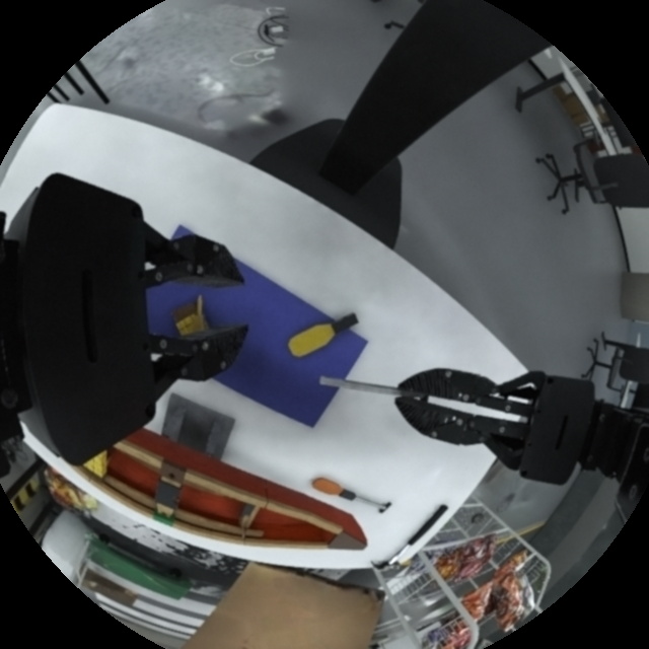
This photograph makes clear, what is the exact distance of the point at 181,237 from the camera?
0.353ft

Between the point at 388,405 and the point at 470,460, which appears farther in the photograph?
the point at 470,460

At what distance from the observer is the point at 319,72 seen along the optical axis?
0.86 meters

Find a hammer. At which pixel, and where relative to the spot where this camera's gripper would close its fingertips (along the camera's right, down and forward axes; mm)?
(434, 518), offset (315, 438, 193)

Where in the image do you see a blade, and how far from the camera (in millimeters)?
(318, 338), 275 millimeters

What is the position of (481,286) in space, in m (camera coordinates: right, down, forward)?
(0.922, -0.224, 1.253)

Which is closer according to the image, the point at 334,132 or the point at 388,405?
the point at 388,405

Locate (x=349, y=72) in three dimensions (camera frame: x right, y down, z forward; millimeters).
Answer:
(142, -1441, 894)

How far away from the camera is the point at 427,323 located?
31.9 cm

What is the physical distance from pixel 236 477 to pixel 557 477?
261 mm

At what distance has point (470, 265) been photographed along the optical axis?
1.21 m

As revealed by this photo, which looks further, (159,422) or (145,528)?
(145,528)

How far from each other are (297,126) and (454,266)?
1.07 metres

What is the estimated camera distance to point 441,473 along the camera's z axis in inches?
14.92

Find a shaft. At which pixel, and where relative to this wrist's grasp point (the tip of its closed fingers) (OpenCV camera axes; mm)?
(363, 387), offset (112, 74, 27)

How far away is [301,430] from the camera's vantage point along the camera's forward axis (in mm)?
297

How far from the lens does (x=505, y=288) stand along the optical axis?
1314 millimetres

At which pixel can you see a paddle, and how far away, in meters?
[333, 487], 0.314 meters

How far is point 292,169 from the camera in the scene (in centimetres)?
68.6

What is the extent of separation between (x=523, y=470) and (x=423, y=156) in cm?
144.5

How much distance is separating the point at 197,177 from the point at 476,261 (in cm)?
144.1
